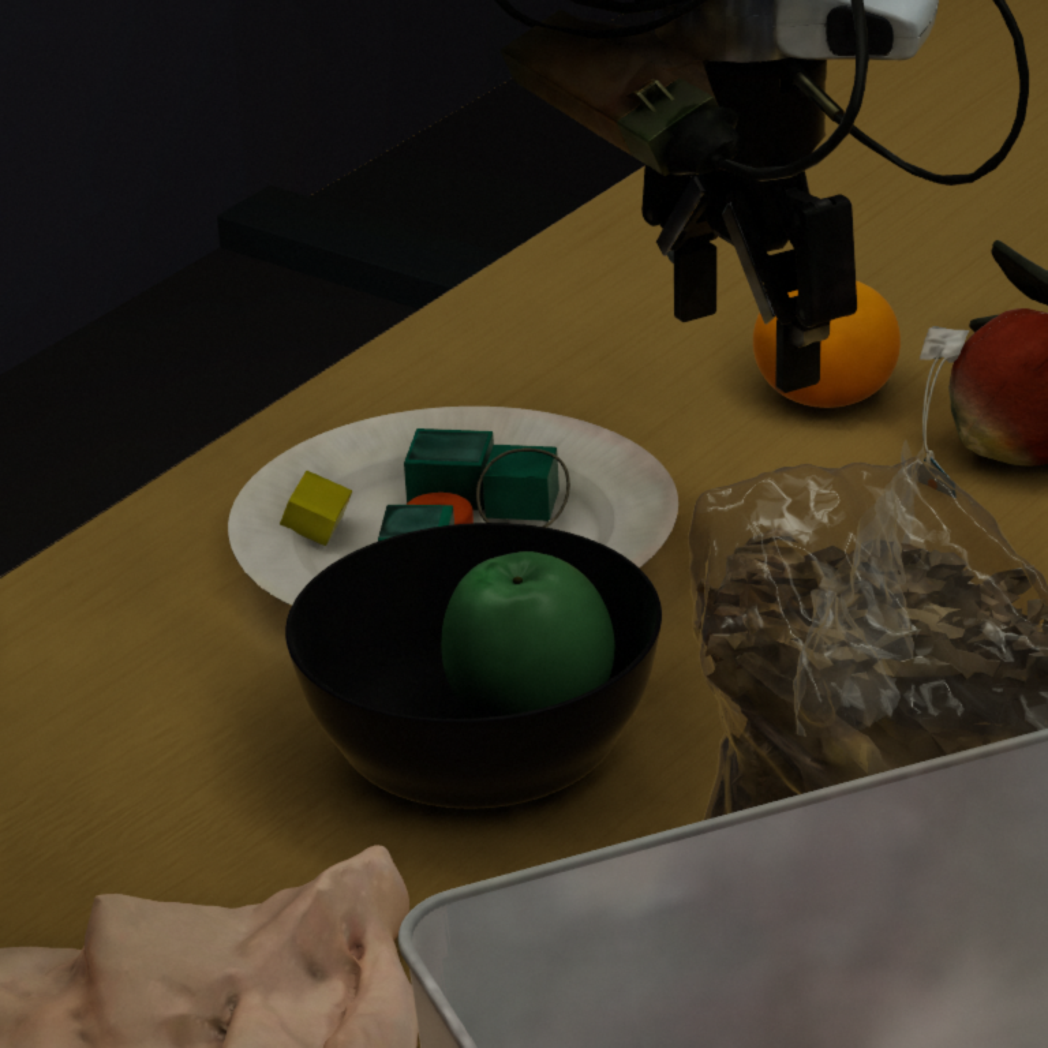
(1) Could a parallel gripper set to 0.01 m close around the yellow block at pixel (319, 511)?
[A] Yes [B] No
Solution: B
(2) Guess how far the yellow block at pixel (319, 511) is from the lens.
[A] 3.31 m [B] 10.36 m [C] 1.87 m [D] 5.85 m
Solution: C
